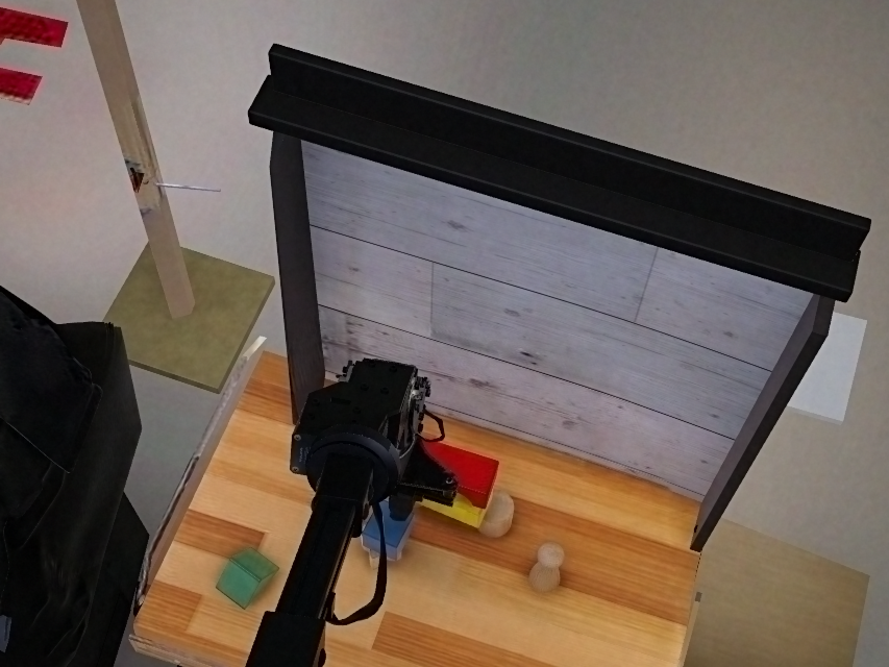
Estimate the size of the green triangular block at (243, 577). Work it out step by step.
Actual size ~ 4.0 cm
Endpoints: (228, 598), (261, 554)
Size in pixels = sqrt((261 - 228)**2 + (598 - 554)**2) = 55 px
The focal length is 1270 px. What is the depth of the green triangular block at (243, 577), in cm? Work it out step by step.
Depth = focal length * actual size / size in pixels = 1270 * 4.0 / 55 = 92.4 cm
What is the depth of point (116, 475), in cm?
127.0
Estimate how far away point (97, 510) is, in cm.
121.7
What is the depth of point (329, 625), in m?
0.954
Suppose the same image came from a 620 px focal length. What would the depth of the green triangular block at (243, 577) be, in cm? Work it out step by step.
Depth = focal length * actual size / size in pixels = 620 * 4.0 / 55 = 45.1 cm
